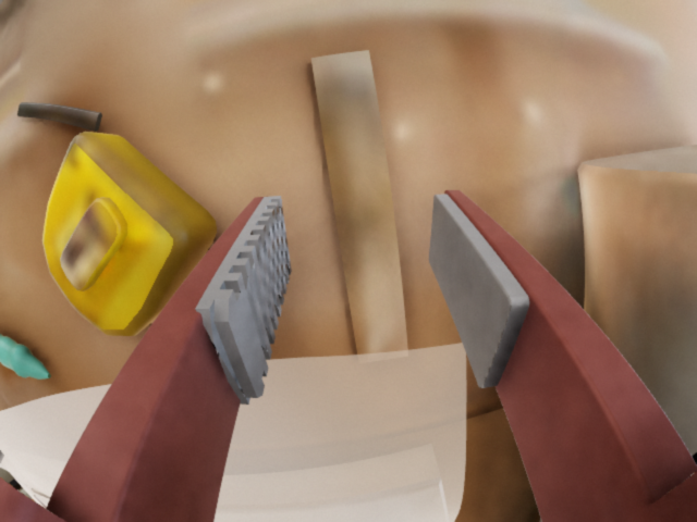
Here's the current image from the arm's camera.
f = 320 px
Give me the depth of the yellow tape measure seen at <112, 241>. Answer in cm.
roughly 7.4 centimetres
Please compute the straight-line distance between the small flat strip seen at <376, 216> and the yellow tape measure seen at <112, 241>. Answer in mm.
roughly 80 millimetres
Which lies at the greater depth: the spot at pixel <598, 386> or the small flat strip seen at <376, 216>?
the small flat strip seen at <376, 216>
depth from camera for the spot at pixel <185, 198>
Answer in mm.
roughly 93 millimetres
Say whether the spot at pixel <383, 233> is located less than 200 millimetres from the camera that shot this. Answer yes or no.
yes
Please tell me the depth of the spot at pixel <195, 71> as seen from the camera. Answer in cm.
roughly 8.7 centimetres
